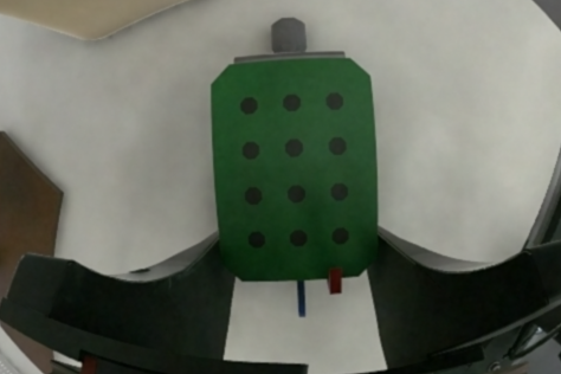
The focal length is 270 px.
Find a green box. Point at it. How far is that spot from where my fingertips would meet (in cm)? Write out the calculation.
Where the fingertips would meet: at (298, 217), depth ≈ 14.1 cm
Green box: at (309, 200), depth ≈ 10.5 cm
Ahead = object depth - fingertip depth = 10.5 - 14.1 = -3.6 cm
Right of the fingertips ≈ 0.3 cm
Down from the fingertips ≈ -1.1 cm
Straight-line distance = sqrt(ahead^2 + right^2 + down^2) = sqrt((-3.6)^2 + 0.3^2 + (-1.1)^2) = 3.8 cm
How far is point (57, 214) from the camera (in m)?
0.171
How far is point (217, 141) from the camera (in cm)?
10.4
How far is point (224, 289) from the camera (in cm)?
11.7
